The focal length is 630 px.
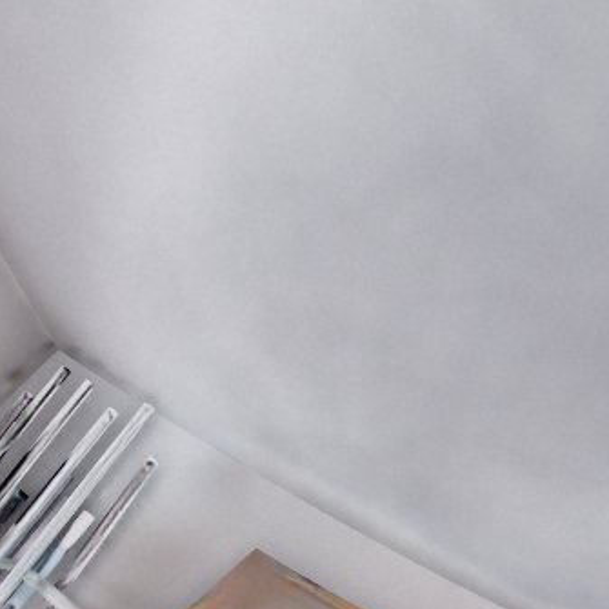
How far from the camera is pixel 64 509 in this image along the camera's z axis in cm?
24.8

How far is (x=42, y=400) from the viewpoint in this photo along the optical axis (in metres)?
0.288

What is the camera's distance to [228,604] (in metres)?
0.212

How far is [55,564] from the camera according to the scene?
9.60 inches
